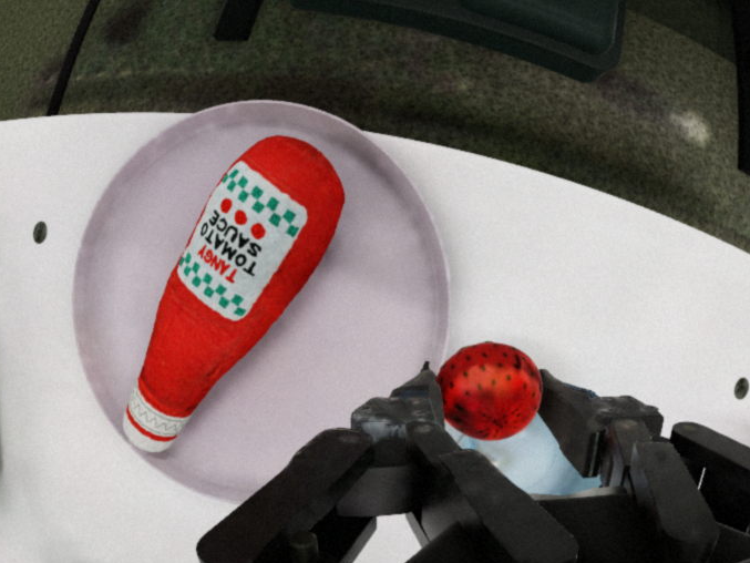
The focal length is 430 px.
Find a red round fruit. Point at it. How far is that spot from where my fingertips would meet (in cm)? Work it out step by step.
Where the fingertips would meet: at (483, 381), depth ≈ 19.3 cm
Red round fruit: at (507, 380), depth ≈ 15.8 cm
Forward = object depth − fingertip depth = 15.8 − 19.3 = -3.5 cm
Right of the fingertips ≈ 0.2 cm
Down from the fingertips ≈ -0.3 cm
Distance = √(forward² + right² + down²) = √((-3.5)² + 0.2² + (-0.3)²) = 3.5 cm
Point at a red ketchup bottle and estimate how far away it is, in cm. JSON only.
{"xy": [270, 190], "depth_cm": 19.0}
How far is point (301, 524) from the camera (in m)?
0.07
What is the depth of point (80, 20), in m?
0.72
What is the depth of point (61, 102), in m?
0.78
